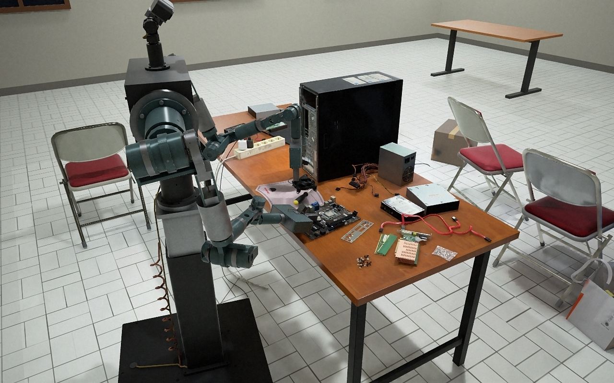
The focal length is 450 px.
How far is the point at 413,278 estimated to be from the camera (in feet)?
4.79

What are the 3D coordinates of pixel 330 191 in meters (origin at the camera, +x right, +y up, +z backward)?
(0.104, 0.001, -1.965)

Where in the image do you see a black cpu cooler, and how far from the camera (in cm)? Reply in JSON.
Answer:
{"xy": [307, 183], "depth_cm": 184.0}

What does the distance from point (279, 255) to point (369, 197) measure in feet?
3.45

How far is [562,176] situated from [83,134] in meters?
2.55

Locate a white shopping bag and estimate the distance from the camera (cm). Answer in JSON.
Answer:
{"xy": [593, 294], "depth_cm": 217.7}

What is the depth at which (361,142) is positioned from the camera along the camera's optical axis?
6.670 ft

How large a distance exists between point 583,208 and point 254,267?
6.176 feet

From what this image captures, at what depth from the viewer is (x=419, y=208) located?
1.76 metres

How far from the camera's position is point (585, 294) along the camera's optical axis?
2.22 metres

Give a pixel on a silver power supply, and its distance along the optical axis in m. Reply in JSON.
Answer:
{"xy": [401, 158], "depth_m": 1.938}

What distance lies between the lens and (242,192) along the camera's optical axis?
138.60 inches

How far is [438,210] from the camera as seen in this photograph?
178.9 centimetres

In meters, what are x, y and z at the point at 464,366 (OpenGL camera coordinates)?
(0.721, -0.803, -2.054)

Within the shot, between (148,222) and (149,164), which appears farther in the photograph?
(148,222)

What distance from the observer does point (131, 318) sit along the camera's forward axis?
7.645ft

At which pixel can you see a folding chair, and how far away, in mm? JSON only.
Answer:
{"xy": [572, 201], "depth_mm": 2200}

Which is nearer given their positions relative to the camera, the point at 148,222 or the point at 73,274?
the point at 73,274

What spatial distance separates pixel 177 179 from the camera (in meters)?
1.36

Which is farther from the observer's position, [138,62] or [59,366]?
[59,366]

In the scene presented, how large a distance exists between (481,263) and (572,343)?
0.85 metres
